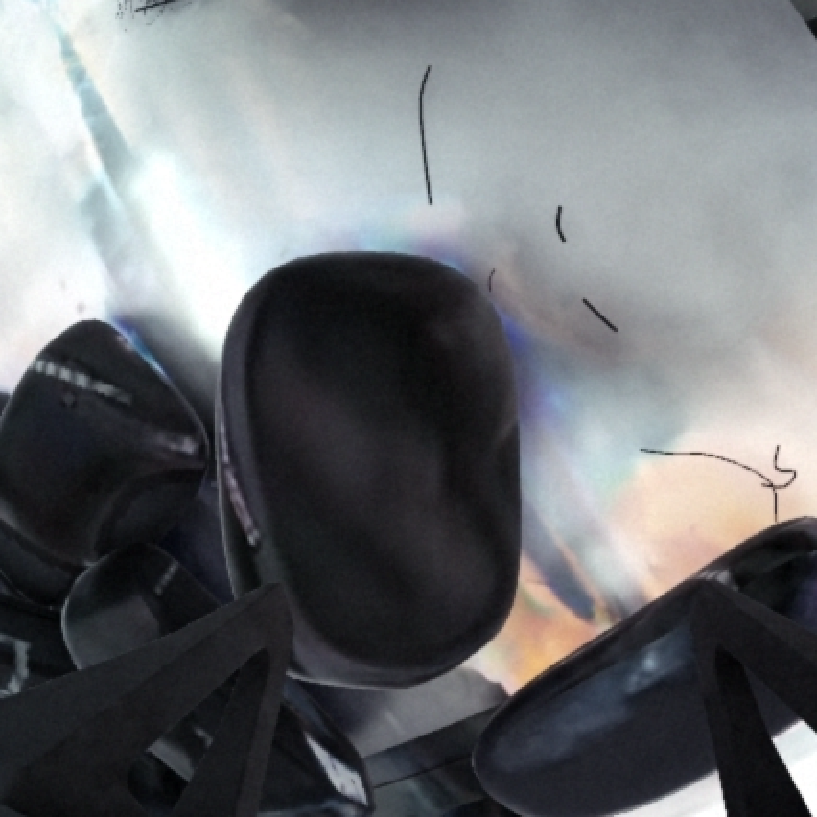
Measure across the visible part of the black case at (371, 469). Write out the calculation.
Real size ≈ 8.0 cm
Edges: (217, 474), (519, 466)
Size in pixels = √((519 - 217)² + (474 - 466)²) = 302 px
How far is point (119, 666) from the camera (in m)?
0.064
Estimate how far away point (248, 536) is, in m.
0.131
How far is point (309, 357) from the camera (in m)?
0.118
